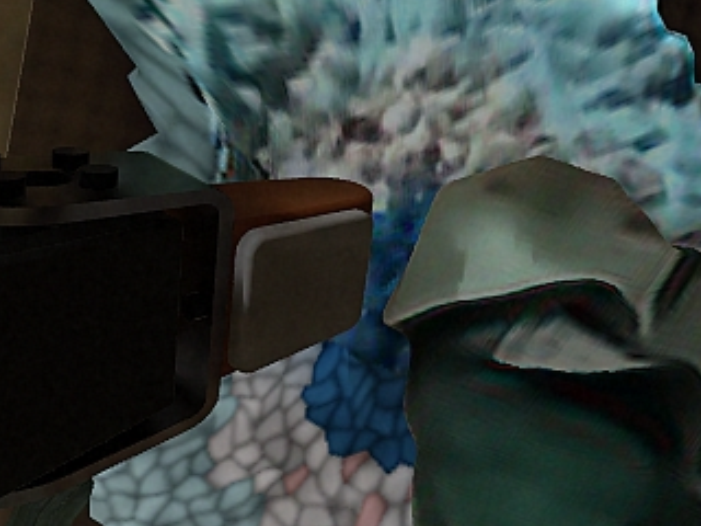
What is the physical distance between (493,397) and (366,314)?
3.8cm

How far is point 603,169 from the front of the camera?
0.372 ft

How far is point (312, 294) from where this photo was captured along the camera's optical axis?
0.289 ft

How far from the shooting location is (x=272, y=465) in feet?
0.498

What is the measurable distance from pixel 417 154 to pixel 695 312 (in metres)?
0.075

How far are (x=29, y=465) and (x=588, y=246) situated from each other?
0.096 meters

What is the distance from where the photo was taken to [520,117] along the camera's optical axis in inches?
4.49

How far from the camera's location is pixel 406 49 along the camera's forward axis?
0.383ft

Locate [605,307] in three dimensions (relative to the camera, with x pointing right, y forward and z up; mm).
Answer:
(60, 112, -11)

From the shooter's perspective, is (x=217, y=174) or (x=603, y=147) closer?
(x=603, y=147)

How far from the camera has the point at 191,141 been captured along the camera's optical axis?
13.4 cm

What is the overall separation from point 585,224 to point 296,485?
0.100 m

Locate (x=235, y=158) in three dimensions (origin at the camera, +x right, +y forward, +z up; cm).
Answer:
(-2.7, 13.5, 2.7)

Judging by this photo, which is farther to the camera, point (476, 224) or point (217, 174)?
point (217, 174)

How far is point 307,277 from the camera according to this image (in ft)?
0.282

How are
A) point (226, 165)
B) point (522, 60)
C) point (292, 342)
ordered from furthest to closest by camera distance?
1. point (226, 165)
2. point (522, 60)
3. point (292, 342)

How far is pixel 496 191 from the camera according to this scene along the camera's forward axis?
0.112 m

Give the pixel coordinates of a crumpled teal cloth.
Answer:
(504,281)
